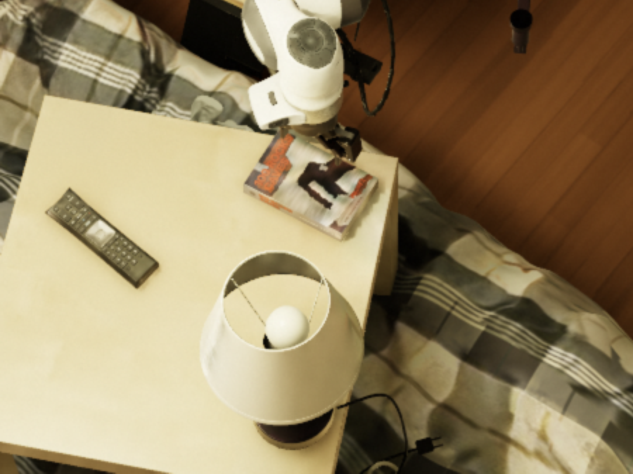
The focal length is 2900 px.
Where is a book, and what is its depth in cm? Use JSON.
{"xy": [341, 199], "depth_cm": 432.1}
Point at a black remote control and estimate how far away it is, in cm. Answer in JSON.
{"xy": [116, 248], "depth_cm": 428.1}
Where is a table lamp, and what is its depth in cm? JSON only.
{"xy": [320, 372], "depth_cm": 387.7}
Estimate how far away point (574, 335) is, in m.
4.70
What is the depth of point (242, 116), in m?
4.87
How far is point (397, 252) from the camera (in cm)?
470.5
